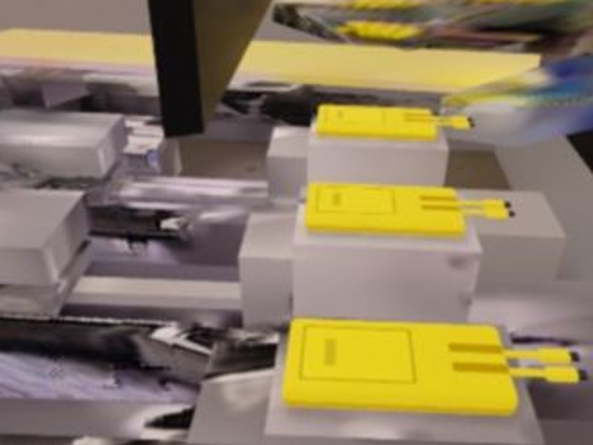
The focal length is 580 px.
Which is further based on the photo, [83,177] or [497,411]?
[83,177]

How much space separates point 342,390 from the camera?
0.341 meters

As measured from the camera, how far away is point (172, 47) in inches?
15.19

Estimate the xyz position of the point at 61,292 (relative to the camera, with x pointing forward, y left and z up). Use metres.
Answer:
(0.580, 0.227, -0.069)

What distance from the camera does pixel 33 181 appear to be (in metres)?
0.760

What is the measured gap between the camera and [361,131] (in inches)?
26.89

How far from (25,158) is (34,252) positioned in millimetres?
235

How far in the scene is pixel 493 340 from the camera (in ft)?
1.228

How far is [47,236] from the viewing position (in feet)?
1.782

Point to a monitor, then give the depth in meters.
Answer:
(197,11), 0.390 meters

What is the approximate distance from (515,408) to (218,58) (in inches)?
13.05

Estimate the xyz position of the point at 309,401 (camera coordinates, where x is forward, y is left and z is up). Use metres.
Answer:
(0.344, -0.009, -0.108)

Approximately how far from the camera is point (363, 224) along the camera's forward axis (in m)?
0.507

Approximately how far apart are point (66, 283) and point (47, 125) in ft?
0.857

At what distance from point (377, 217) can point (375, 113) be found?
245 mm

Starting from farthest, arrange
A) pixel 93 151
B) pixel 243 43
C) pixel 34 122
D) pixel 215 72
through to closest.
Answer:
pixel 34 122
pixel 93 151
pixel 243 43
pixel 215 72

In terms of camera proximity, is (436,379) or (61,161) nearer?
(436,379)

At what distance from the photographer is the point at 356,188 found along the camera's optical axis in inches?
21.71
